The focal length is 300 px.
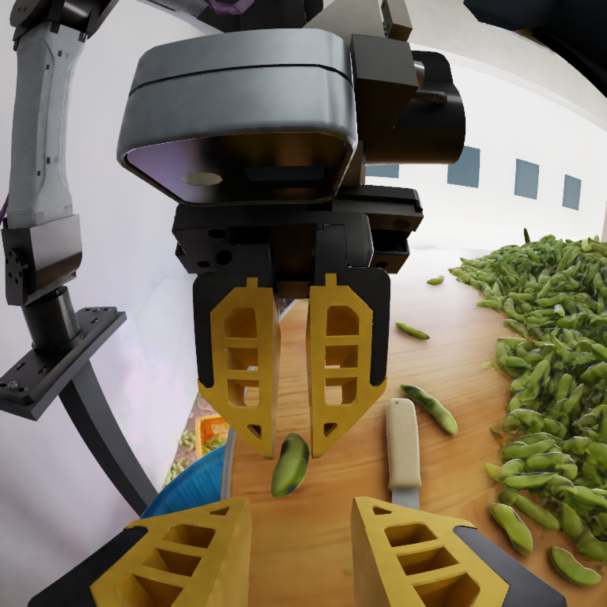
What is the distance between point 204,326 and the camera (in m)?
0.093

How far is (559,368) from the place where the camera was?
19.2cm

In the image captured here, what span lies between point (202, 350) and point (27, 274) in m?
0.243

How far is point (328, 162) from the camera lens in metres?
0.050

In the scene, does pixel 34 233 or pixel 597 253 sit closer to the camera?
pixel 34 233

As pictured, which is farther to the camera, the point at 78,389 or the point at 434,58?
the point at 78,389

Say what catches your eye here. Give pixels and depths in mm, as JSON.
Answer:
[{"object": "beige handled knife", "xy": [399, 429], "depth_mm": 182}, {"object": "green pod", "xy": [288, 476], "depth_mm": 88}]

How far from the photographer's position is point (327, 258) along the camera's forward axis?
0.308 ft

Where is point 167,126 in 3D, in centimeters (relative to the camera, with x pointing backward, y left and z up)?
(-3.6, 2.0, 2.6)

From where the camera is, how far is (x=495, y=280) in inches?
17.25

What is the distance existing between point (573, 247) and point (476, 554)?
0.543 metres

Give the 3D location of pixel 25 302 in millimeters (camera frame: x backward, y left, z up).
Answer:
(-199, 268, 1)

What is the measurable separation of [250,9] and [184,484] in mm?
412

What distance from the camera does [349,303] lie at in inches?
3.72

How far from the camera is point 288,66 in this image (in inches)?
1.41

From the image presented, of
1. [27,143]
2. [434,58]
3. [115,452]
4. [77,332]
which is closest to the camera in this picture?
[434,58]

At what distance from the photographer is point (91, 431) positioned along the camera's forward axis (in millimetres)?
292

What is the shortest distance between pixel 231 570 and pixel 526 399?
0.258 metres
